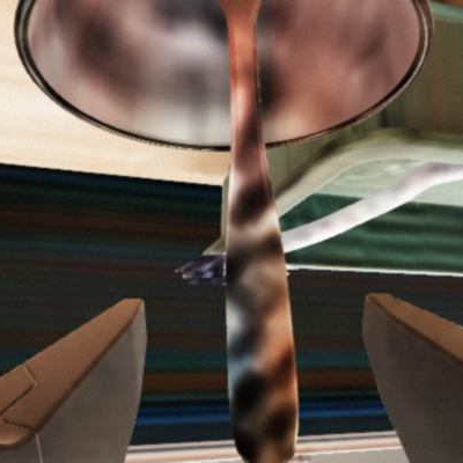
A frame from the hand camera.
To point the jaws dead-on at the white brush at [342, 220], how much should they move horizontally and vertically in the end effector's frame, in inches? 2.9 in right; 1.9 in down
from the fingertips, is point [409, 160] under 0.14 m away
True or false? False
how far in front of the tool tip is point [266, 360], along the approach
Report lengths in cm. 1.9 cm
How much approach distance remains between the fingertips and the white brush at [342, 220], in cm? 21.4 cm
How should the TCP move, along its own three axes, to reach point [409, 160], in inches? 5.2 in right; 0.8 in down; 10.4 in forward
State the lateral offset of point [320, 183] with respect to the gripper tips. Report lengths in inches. 1.6 in right
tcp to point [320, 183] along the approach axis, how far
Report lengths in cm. 12.5 cm
